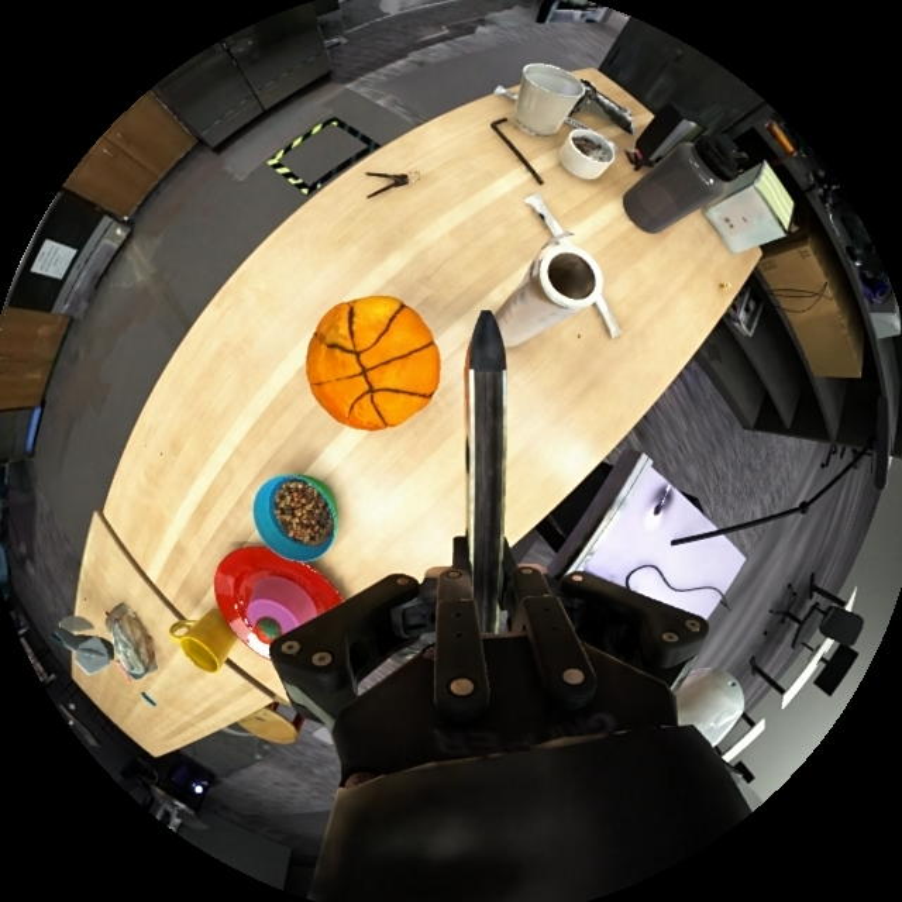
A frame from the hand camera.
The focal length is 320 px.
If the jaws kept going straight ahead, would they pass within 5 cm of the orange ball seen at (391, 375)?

no

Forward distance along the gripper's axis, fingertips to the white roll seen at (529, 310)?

For the fingertips to be even with the white roll seen at (529, 310), the arm must advance 12.2 cm.

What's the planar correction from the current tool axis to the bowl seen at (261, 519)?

The sideways and vertical offset from the gripper's axis to the bowl seen at (261, 519) is 27.4 cm left and 7.5 cm down.

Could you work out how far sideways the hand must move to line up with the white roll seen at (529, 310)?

Laterally, the white roll seen at (529, 310) lies away from the gripper tips by 5.3 cm right.

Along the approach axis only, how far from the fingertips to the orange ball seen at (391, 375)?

Projected onto the approach axis, the distance from the fingertips to the orange ball seen at (391, 375) comes to 13.6 cm.

